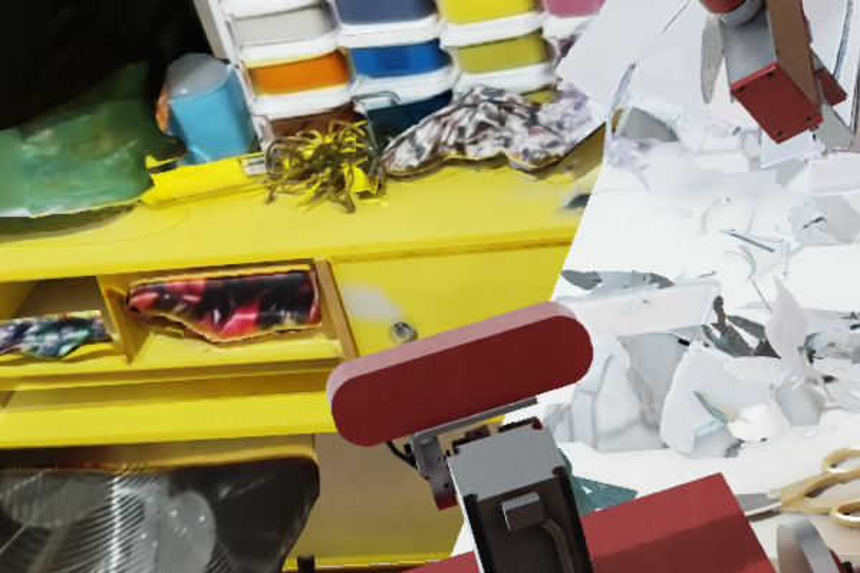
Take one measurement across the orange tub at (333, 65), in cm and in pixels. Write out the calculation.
Physical size ≈ 6.3 cm
Opposite edges: (290, 39), (301, 93)
Size in the image = √((301 - 290)² + (93 - 39)²) = 55 px
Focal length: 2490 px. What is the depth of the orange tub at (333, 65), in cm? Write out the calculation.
Distance = focal length × physical size / size in the image = 2490 × 6.3 / 55 = 285.2 cm
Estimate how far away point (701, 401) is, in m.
1.961
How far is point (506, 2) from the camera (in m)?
2.756
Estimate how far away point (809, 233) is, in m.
2.231
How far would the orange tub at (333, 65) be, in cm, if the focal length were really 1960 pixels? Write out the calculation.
Distance = focal length × physical size / size in the image = 1960 × 6.3 / 55 = 224.5 cm
